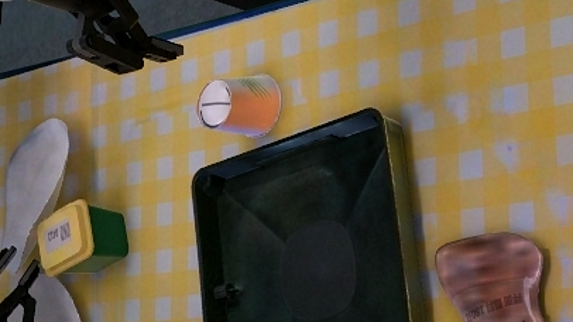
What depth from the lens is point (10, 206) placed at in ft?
5.76

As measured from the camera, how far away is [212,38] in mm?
1546

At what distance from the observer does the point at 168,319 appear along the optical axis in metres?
1.53

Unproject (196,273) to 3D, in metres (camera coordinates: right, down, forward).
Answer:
(-0.101, 0.127, 1.511)

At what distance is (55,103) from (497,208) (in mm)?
702

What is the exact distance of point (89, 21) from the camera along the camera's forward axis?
1.04m

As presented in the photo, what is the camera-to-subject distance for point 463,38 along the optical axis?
1.30 meters

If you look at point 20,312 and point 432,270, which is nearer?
point 432,270

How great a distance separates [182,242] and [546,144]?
0.49m

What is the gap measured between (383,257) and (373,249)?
0.053ft

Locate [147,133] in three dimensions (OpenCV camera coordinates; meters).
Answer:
(-0.166, -0.033, 1.602)

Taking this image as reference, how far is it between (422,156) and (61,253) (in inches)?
18.85

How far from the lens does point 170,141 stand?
1.57 metres

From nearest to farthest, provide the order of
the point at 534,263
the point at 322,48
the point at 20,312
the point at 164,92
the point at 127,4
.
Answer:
the point at 127,4
the point at 534,263
the point at 322,48
the point at 164,92
the point at 20,312

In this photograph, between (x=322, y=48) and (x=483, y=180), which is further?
(x=322, y=48)

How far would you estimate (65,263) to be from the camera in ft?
5.14

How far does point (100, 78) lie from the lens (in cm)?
167.5
